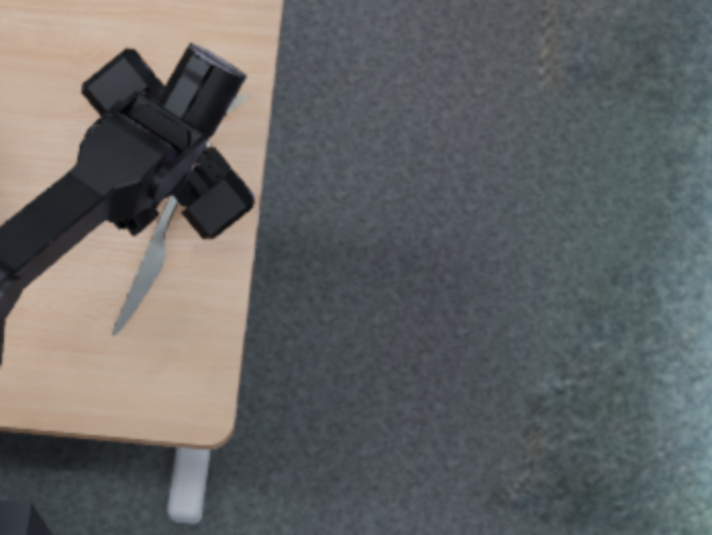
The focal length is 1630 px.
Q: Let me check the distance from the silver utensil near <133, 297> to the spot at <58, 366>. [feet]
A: 0.3 ft
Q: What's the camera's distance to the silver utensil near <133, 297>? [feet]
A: 5.3 ft
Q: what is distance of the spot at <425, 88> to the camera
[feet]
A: 7.9 ft
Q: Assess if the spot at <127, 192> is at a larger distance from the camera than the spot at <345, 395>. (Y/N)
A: N
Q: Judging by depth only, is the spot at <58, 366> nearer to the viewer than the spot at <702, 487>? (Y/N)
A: Y
